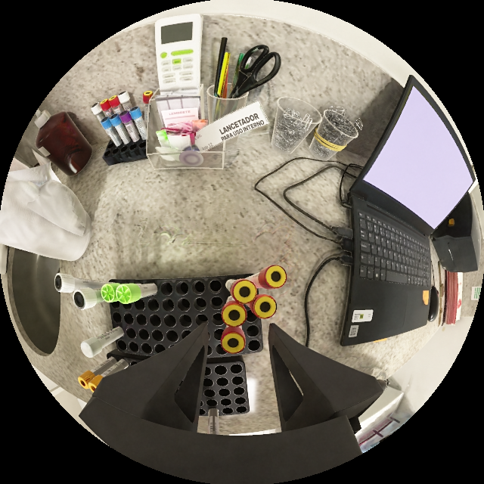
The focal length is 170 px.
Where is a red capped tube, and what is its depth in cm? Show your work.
Pixel: (244, 293)
Endpoints: (241, 279), (241, 303)
Span in pixels = 303 - 279 = 24 px
Actual span ≈ 1.4 cm
Distance from the camera = focal length * actual span / span in pixels = 170 * 1.4 / 24 = 9.9 cm
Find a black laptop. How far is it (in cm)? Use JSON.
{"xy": [404, 197], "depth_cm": 21.3}
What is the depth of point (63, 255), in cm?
14.0
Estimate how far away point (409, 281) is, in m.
0.22
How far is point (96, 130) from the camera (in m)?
0.18
